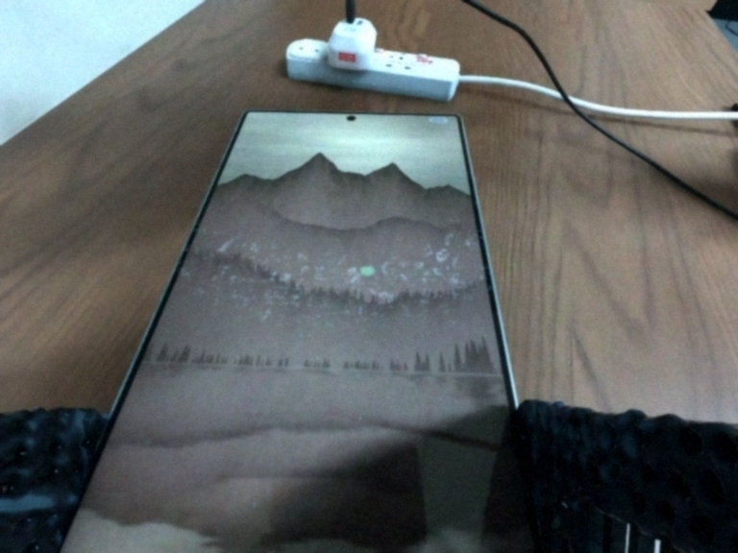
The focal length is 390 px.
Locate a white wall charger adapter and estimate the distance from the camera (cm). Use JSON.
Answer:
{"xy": [356, 38], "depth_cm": 41.1}

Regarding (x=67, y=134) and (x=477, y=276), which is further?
(x=67, y=134)

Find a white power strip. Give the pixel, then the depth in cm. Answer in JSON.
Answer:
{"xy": [400, 74], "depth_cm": 43.8}

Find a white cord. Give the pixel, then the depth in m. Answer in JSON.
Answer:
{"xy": [626, 112], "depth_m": 0.427}

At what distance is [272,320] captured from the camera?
0.085 metres

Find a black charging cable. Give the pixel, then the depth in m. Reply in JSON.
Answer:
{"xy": [477, 6], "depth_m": 0.297}

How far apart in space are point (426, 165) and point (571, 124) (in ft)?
1.312

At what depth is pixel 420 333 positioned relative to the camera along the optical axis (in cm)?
8.3

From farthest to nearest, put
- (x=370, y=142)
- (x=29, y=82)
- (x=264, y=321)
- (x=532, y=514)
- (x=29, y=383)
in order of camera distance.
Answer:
(x=29, y=82) → (x=29, y=383) → (x=370, y=142) → (x=264, y=321) → (x=532, y=514)

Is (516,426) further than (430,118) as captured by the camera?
No

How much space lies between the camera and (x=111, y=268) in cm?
28.8

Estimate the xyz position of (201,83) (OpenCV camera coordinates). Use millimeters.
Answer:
(-198, -229, 456)

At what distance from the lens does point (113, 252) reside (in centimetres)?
29.7

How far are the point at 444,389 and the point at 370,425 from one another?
0.053 ft

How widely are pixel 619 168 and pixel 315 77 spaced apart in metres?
0.348

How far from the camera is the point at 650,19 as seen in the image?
632 mm

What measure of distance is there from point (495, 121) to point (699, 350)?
0.954 feet

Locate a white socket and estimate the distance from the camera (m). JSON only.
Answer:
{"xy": [314, 50], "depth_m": 0.452}

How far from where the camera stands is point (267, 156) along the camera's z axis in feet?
0.399

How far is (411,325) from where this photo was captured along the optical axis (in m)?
0.085

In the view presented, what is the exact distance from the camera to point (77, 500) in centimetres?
6.4

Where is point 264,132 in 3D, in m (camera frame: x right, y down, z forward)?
(-0.035, -0.048, 0.130)
